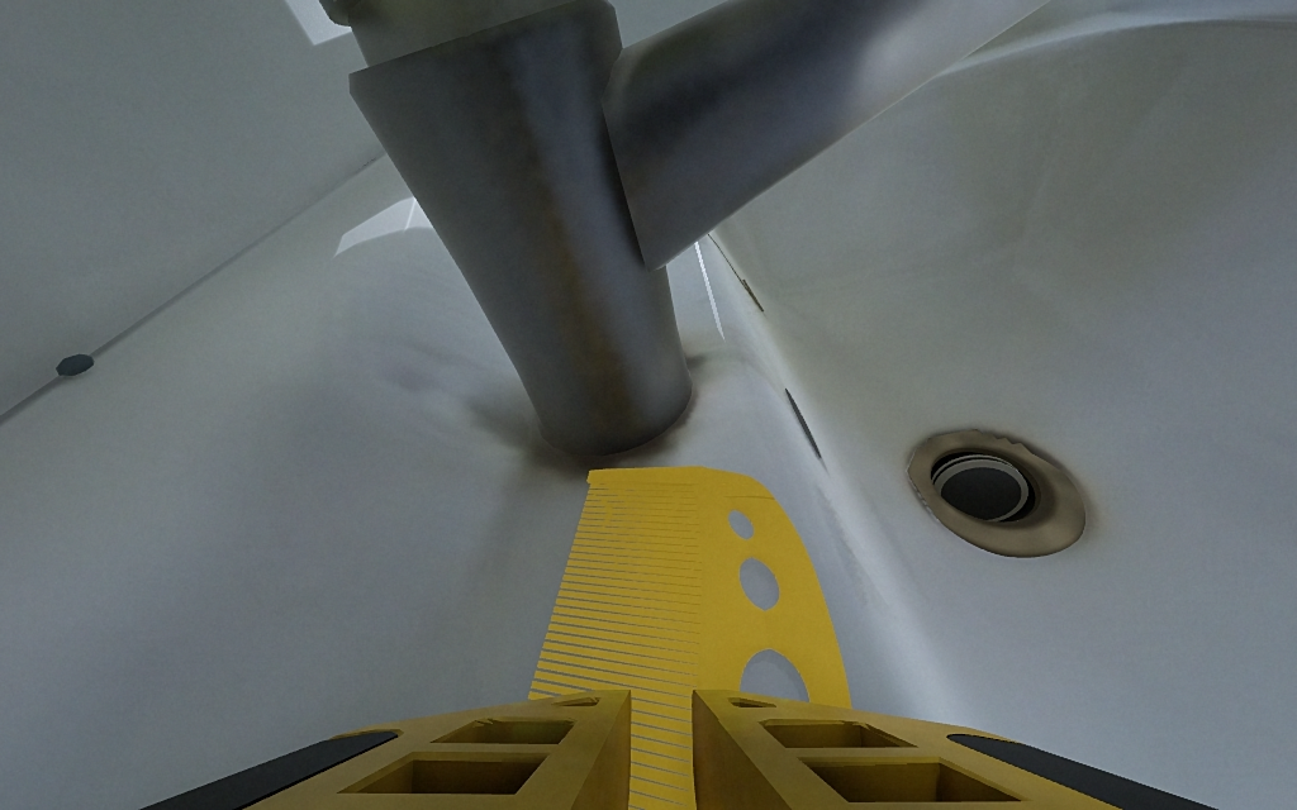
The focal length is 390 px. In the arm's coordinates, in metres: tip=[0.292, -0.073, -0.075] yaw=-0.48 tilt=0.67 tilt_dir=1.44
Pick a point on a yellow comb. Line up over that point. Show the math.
Yellow comb: at (690, 546)
Spot straight below the gripper: (665, 732)
Error right in the image ≈ 0.007 m
Error up in the image ≈ 0.031 m
Image right, in the arm's axes = (cos(yaw), sin(yaw)) = (cos(-0.48), sin(-0.48)) = (0.887, -0.462)
Image up, in the arm's axes = (-sin(yaw), cos(yaw)) = (0.462, 0.887)
Move = error right × image right + error up × image up = 0.007 × (0.887, -0.462) + 0.031 × (0.462, 0.887) = (0.021, 0.024) m
Goal = tip + move = (0.292, -0.073) + (0.021, 0.024) = (0.313, -0.049) m
Distance to move = √(0.021² + 0.024²) = 0.032 m
Lined up before moving (within 0.02 m)? 0.032 ≥ 0.02, so no
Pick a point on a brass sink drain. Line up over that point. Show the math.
Brass sink drain: at (1063, 518)
Spot straight below the gripper: (665, 732)
Error right in the image ≈ 0.158 m
Error up in the image ≈ 0.076 m
Image right, in the arm's axes = (cos(yaw), sin(yaw)) = (cos(-0.48), sin(-0.48)) = (0.887, -0.462)
Image up, in the arm's axes = (-sin(yaw), cos(yaw)) = (0.462, 0.887)
Move = error right × image right + error up × image up = 0.158 × (0.887, -0.462) + 0.076 × (0.462, 0.887) = (0.175, -0.006) m
Goal = tip + move = (0.292, -0.073) + (0.175, -0.006) = (0.467, -0.079) m
Distance to move = √(0.175² + (-0.006)²) = 0.175 m
Lined up before moving (within 0.02 m)? 0.175 ≥ 0.02, so no
